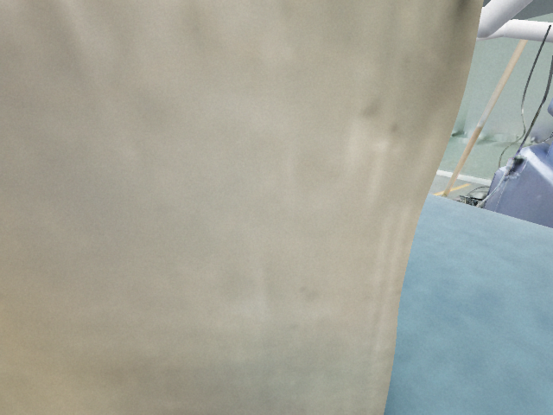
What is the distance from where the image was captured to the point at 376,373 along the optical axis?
8.4 centimetres

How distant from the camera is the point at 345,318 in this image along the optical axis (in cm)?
6.9

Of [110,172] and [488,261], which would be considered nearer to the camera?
[110,172]

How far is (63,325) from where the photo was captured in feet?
0.164

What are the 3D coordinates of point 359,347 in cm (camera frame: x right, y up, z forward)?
(2.7, -4.6, 7.6)

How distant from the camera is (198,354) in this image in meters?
0.062

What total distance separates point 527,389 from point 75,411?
0.188 metres

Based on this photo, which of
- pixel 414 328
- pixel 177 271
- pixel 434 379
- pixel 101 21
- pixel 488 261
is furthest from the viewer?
pixel 488 261

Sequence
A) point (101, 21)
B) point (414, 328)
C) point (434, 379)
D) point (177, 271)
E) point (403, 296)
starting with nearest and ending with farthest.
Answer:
1. point (101, 21)
2. point (177, 271)
3. point (434, 379)
4. point (414, 328)
5. point (403, 296)

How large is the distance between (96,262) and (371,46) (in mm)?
61

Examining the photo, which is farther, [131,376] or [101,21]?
[131,376]

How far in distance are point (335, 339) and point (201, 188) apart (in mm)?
62

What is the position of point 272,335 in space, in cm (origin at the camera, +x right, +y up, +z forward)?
(-0.1, -3.6, 6.5)

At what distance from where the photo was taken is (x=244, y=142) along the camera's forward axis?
0.039 metres

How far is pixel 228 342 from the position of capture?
6.3 centimetres

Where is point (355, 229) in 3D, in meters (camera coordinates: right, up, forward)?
(0.019, -0.005, 0.055)

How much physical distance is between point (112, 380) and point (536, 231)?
1.164 ft

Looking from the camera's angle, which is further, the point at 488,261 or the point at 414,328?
the point at 488,261

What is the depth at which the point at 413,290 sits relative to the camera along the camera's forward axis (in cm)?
17.7

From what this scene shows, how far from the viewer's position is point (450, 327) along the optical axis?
14.7 centimetres

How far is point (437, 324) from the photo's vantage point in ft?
0.491

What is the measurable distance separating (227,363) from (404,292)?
0.157 m

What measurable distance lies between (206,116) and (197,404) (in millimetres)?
81
